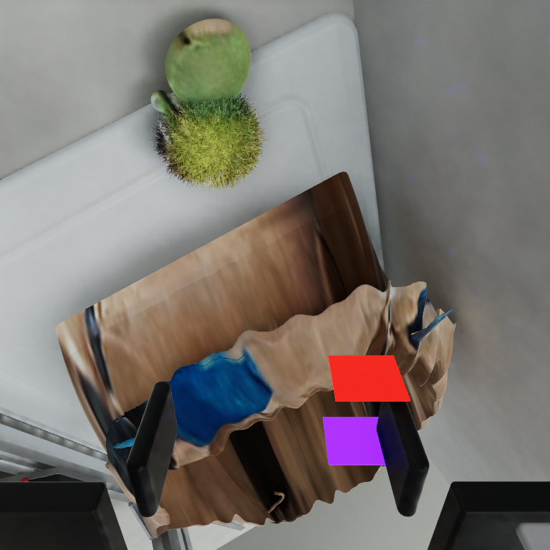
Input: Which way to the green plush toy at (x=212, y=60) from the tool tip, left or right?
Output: Left.
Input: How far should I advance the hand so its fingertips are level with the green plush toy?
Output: 0.104 m.
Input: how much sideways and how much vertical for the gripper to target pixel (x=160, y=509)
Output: 0.068 m left and 0.153 m down.
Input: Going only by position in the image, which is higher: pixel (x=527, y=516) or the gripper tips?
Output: The gripper tips.
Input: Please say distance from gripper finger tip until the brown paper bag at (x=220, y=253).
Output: 0.154 m.
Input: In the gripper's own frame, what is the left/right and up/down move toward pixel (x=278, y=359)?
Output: 0.001 m right and 0.047 m down.
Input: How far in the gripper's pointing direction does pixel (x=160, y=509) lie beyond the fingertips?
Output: 0.059 m.
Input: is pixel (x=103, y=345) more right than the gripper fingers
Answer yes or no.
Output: No.
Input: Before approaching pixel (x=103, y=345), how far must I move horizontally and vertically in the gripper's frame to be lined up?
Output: 0.102 m left and 0.067 m down.
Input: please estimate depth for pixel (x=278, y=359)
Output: 0.197 m.
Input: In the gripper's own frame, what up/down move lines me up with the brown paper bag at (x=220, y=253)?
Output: 0.027 m down.
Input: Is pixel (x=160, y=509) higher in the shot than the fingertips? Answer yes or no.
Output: No.
